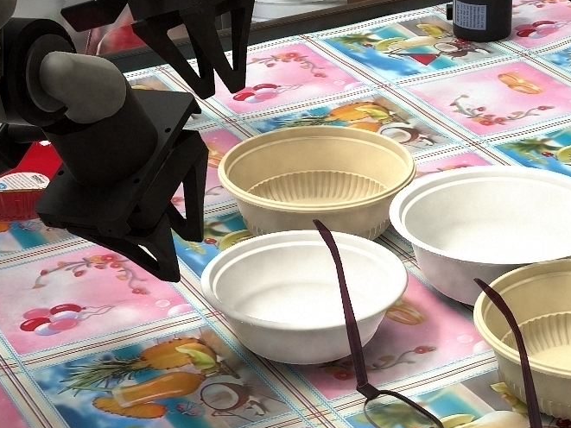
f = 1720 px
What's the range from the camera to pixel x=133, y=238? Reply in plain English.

About 1003 mm.

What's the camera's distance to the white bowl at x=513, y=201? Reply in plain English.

Estimated at 1243 mm.

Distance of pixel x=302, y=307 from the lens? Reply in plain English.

Around 1176 mm.

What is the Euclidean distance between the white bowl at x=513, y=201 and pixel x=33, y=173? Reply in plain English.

Estimated: 394 mm.

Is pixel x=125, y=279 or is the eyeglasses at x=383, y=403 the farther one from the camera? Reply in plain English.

Pixel x=125, y=279 is the more distant one.

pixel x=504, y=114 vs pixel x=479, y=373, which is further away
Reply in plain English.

Pixel x=504, y=114 is further away.

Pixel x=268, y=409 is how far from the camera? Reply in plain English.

Roughly 1065 mm.

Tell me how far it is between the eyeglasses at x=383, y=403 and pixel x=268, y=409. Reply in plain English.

Just about 72 mm.

